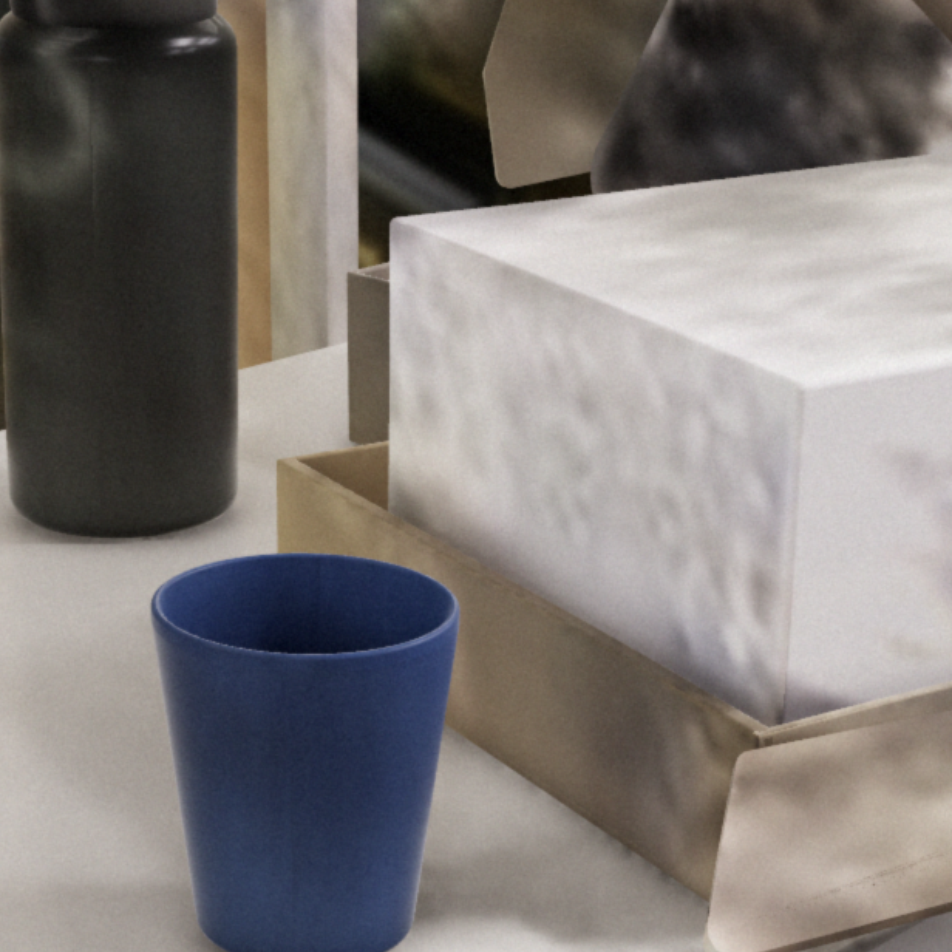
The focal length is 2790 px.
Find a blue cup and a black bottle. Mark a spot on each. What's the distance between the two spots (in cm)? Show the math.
Blue cup: at (269, 711), depth ≈ 61.1 cm
Black bottle: at (138, 363), depth ≈ 88.1 cm
Difference in the image plane ≈ 13.1 cm
Depth difference = 88.1 - 61.1 = 27.0 cm
Straight-line distance = √(difference in the image plane² + depth difference²) = √(13.1² + 27.0²) = 30.0 cm
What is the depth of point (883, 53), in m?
0.949
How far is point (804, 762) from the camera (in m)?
0.639
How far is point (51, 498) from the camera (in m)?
0.902
